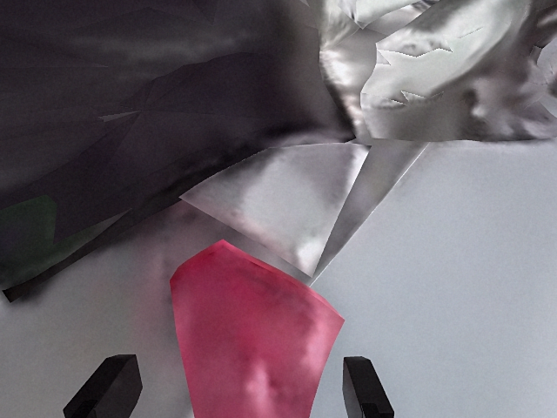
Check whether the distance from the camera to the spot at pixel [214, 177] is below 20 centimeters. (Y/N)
Y
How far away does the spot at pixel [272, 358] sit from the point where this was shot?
Approx. 10 centimeters
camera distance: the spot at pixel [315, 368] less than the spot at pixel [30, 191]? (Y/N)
Y
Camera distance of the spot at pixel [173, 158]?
Approx. 15 centimeters
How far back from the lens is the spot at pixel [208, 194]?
Approx. 13 centimeters
